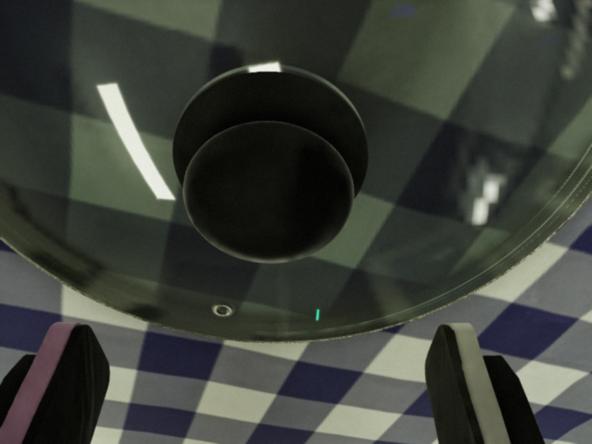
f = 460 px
Depth of the point at (59,391) from the viewer? No need to be exact. Answer: Its depth is about 9 cm.
Give me the direct distance from the point at (266,439) to the point at (28,366). No need to be exact. Answer: Roughly 28 cm.
Judging from the image, how far is the point at (210,428) from the point at (59,391)? No need to be exact. Answer: About 26 cm, straight-line.
Depth estimate for the point at (210,428), please. No need to be exact. Answer: Looks like 32 cm.
Is the point at (322,396) nearer than 50 cm to the camera or not? Answer: yes
What is the distance between the point at (436,348) and the point at (322,396), measured point to point? No need to be exact. Answer: Around 21 cm.
From the camera's point of view, which is nearer: the point at (508,298) or the point at (28,366)? Answer: The closer one is the point at (28,366).
